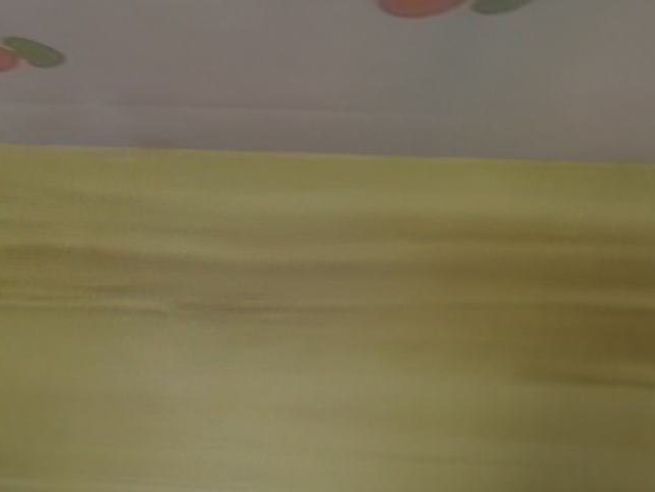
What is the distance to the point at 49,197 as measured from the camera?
0.40 metres

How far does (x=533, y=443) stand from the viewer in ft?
1.20

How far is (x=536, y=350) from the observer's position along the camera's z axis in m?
0.37

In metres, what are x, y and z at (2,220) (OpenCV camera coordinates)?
(-0.179, -0.014, 0.401)

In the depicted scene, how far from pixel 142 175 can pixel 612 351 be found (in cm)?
26.9

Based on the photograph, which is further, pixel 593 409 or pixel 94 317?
pixel 94 317

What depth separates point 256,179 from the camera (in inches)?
15.55

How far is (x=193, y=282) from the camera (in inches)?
15.30

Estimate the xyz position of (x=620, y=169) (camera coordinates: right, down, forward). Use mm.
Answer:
(159, -41, 382)

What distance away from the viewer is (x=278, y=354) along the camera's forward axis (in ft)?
1.25

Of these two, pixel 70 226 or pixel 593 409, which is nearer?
pixel 593 409

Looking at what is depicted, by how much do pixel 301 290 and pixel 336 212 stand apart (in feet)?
0.15

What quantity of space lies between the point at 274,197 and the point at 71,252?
115 mm

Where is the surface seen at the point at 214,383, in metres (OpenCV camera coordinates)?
(-0.060, 0.073, 0.380)

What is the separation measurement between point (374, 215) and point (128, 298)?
140 mm

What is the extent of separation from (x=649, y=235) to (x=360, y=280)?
6.13 inches

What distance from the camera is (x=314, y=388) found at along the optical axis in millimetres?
376

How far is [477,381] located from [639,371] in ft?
0.27

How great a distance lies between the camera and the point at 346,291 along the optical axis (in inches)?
15.06

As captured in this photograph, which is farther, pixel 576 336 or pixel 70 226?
pixel 70 226

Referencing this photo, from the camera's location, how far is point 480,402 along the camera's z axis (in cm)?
36.9
